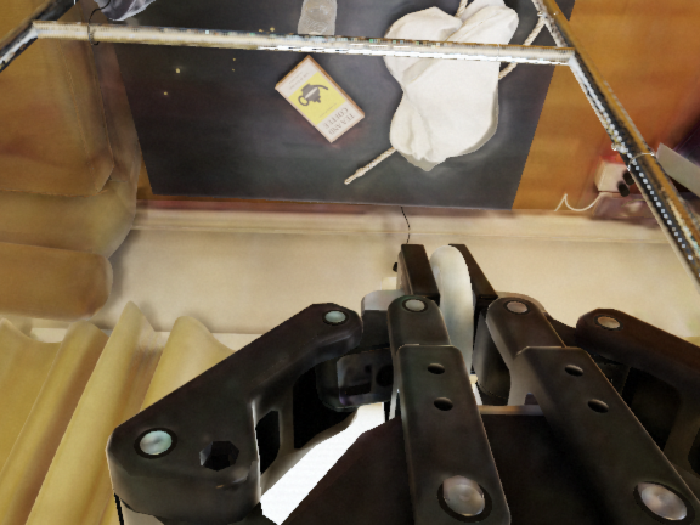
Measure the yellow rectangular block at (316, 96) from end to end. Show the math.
Physical size ≈ 17.7 cm
Endpoints: (291, 70), (348, 129)
Size in the image = sqrt((348 - 291)^2 + (129 - 70)^2) = 82 px
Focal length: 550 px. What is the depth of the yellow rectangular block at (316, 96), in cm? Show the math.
Distance from the camera = focal length * physical size / size in the image = 550 * 17.7 / 82 = 118.7 cm
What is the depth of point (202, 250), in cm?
182.2
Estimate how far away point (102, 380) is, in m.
1.14
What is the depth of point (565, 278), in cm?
172.1
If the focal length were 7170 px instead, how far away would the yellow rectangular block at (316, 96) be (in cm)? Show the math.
Distance from the camera = focal length * physical size / size in the image = 7170 * 17.7 / 82 = 1547.7 cm
